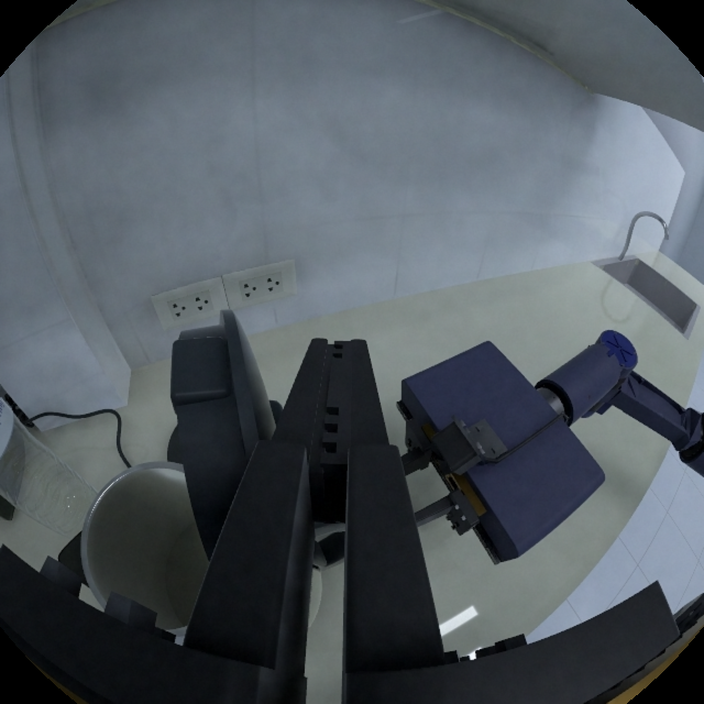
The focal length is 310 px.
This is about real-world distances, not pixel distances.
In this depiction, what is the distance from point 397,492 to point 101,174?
466mm

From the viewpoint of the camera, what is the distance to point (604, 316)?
2.114 feet

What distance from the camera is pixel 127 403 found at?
0.40m

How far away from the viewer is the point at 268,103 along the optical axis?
0.30 m

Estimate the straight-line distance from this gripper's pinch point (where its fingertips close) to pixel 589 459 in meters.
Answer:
0.19

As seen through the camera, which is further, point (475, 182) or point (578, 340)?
point (578, 340)

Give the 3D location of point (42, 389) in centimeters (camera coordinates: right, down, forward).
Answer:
(-48.0, 5.9, 30.1)

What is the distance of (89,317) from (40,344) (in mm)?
89

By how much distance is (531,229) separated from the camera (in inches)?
26.56

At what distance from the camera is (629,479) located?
12.38 inches

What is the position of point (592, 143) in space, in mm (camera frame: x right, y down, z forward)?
(695, -603, 547)

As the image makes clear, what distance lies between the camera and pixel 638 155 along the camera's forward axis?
0.66 meters

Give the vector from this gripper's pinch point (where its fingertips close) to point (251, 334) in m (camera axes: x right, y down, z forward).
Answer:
(-0.178, -0.035, 0.461)

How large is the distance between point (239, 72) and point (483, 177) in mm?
483

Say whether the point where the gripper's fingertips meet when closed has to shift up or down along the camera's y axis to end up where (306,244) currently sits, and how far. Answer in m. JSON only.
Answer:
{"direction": "up", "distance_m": 0.176}

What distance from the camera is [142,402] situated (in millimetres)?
410

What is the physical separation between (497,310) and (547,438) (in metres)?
0.51

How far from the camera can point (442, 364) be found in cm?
22.6

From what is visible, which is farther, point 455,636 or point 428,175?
point 428,175

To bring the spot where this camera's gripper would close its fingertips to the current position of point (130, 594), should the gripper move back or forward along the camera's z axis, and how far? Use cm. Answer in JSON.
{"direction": "forward", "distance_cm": 5.8}

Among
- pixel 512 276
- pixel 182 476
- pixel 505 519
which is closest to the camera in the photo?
pixel 505 519

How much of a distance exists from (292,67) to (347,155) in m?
0.16

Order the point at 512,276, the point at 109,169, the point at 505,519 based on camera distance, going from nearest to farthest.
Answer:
the point at 505,519, the point at 109,169, the point at 512,276

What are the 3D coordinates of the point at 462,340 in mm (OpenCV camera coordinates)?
(203, -21, 541)

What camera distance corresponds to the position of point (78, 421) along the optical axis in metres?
0.36

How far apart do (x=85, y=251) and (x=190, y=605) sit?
45.7cm

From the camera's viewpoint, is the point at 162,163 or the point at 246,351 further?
the point at 162,163
